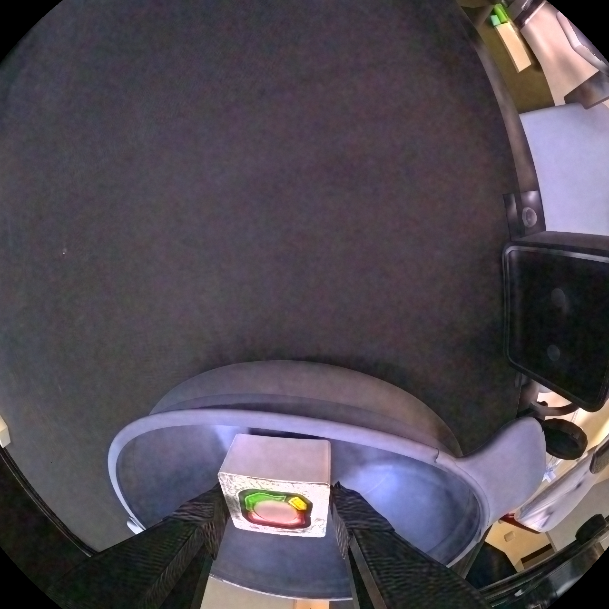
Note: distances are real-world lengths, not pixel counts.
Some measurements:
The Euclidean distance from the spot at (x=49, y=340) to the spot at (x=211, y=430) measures 0.125 metres.
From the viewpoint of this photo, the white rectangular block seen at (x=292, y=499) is 0.073 metres away.
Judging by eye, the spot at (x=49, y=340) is 0.113 metres from the camera.
